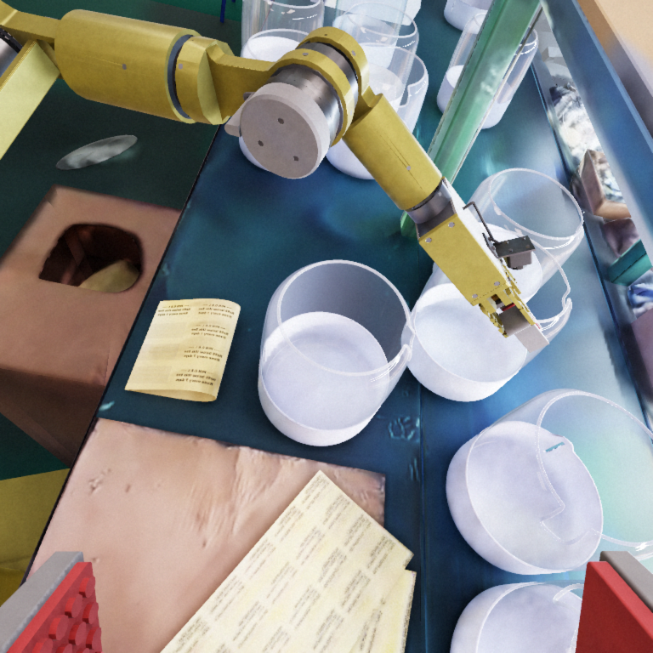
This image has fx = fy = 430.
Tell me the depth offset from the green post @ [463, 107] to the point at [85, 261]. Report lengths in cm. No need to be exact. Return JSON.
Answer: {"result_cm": 40}
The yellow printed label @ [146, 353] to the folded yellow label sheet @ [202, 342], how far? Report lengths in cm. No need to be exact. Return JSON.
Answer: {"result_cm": 8}
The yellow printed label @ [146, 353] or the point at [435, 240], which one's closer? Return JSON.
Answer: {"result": "point at [435, 240]"}
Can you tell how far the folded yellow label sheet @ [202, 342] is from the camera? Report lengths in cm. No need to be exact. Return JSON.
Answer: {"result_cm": 60}
